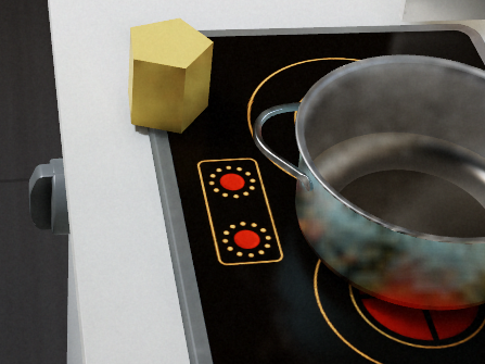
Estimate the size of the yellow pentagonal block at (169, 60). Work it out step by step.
Real size ≈ 5.3 cm
Edges: (166, 130), (172, 19)
Size in pixels = √((172 - 166)² + (130 - 19)²) = 111 px
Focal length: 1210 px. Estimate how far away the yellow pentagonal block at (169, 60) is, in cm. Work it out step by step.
Distance = focal length × real size / size in pixels = 1210 × 5.3 / 111 = 57.8 cm
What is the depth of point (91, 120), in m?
0.591
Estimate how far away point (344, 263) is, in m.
0.505
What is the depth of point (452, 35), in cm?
67.9
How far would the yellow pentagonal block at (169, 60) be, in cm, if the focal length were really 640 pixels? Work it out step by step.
Distance = focal length × real size / size in pixels = 640 × 5.3 / 111 = 30.6 cm
